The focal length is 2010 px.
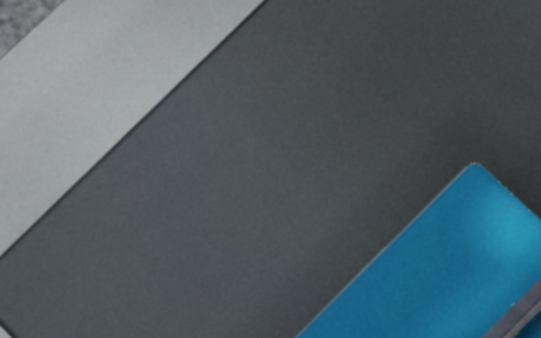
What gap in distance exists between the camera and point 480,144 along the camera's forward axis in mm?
1072

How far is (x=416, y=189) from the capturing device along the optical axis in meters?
1.071

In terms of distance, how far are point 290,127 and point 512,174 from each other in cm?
12.3

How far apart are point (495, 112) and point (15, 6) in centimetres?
108.2

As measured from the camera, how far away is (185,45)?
1235 mm

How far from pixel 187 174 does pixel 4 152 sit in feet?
0.598

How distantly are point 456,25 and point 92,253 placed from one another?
0.233 metres

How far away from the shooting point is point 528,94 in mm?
1076

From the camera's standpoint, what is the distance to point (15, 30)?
2.072 m

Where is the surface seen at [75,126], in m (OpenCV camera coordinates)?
(-0.119, -0.026, 1.229)

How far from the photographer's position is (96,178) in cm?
109.8

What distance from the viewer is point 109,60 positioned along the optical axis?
123.8 cm

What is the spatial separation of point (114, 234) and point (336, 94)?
0.142 metres

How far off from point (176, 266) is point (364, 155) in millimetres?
117

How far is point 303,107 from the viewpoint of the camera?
109.2cm

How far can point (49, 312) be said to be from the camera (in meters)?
1.080

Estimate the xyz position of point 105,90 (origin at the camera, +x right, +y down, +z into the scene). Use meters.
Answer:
(-0.101, -0.048, 1.233)

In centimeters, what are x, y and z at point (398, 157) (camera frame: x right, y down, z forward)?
(6.9, -0.6, 107.7)
